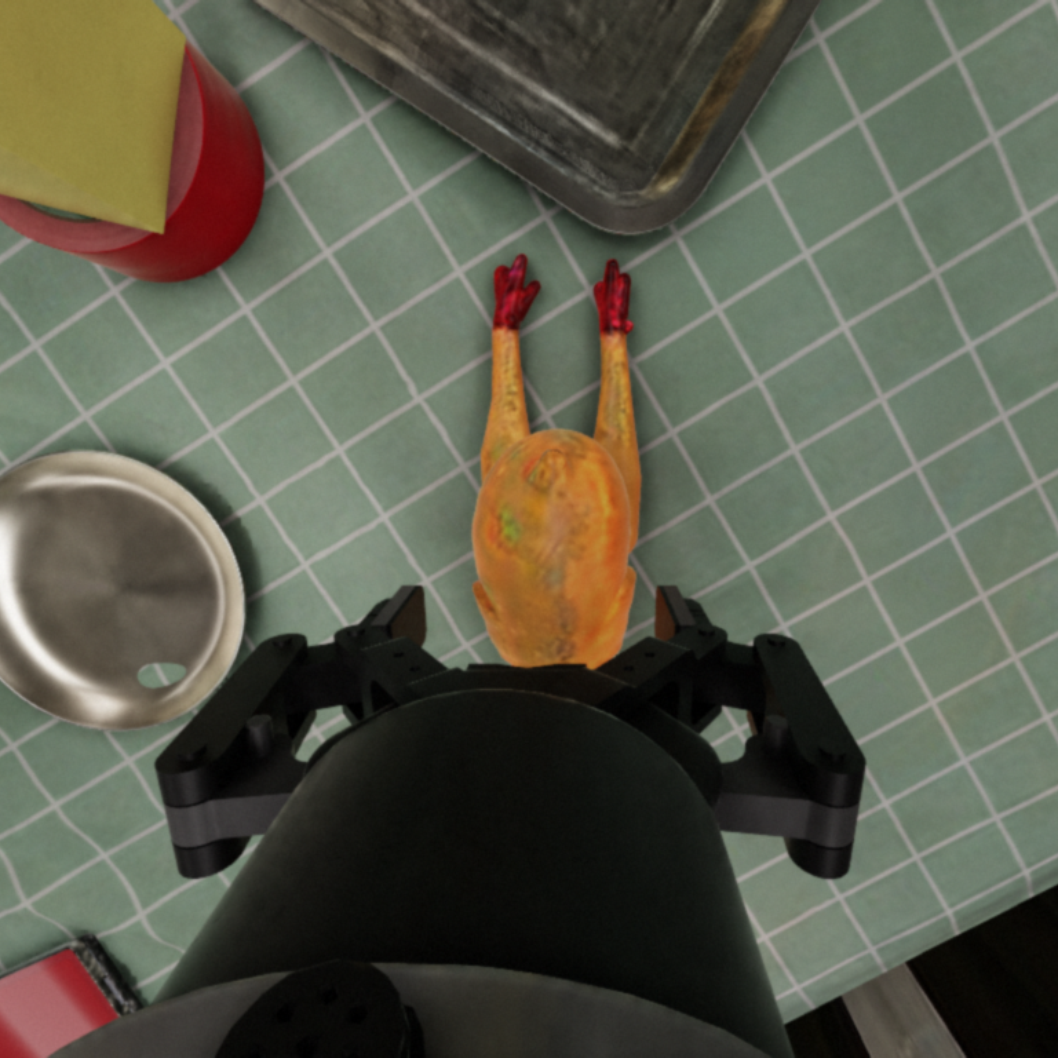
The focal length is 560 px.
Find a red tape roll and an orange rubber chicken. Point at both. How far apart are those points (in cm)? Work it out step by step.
Red tape roll: at (214, 172), depth ≈ 22.3 cm
Orange rubber chicken: at (572, 500), depth ≈ 20.8 cm
Offset in the image plane ≈ 19.5 cm
Depth offset = 22.3 - 20.8 = 1.5 cm
Straight-line distance = √(offset in the image plane² + depth offset²) = √(19.5² + 1.5²) = 19.6 cm
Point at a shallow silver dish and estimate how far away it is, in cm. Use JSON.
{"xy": [58, 557], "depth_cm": 27.9}
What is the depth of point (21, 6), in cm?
15.2
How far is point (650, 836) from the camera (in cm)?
6.4
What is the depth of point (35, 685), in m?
0.281
